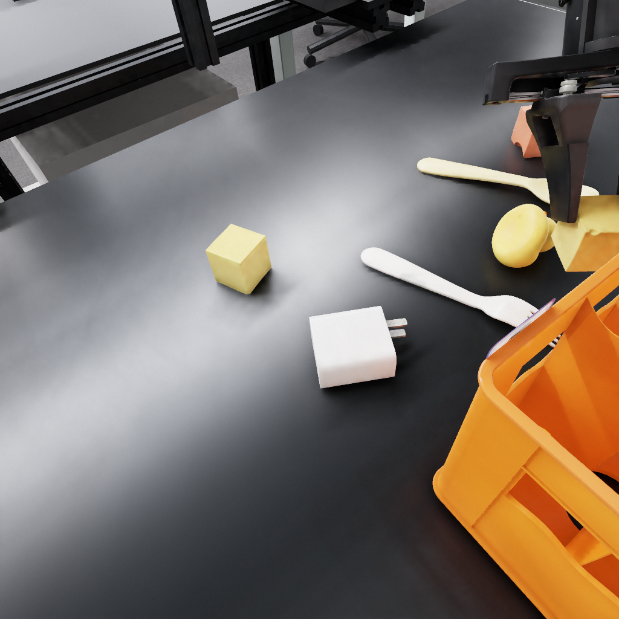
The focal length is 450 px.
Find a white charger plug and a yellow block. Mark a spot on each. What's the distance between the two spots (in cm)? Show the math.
White charger plug: at (344, 355), depth ≈ 28.4 cm
Yellow block: at (243, 254), depth ≈ 33.7 cm
Offset in the image plane ≈ 10.0 cm
Depth offset = 33.7 - 28.4 = 5.3 cm
Straight-line distance = sqrt(offset in the image plane^2 + depth offset^2) = sqrt(10.0^2 + 5.3^2) = 11.3 cm
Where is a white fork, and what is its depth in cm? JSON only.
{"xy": [381, 258], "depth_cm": 36.5}
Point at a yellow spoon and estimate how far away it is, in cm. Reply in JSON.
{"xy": [439, 165], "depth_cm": 43.4}
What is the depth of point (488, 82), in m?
0.267
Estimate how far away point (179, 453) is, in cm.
28.3
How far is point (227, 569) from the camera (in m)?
0.241
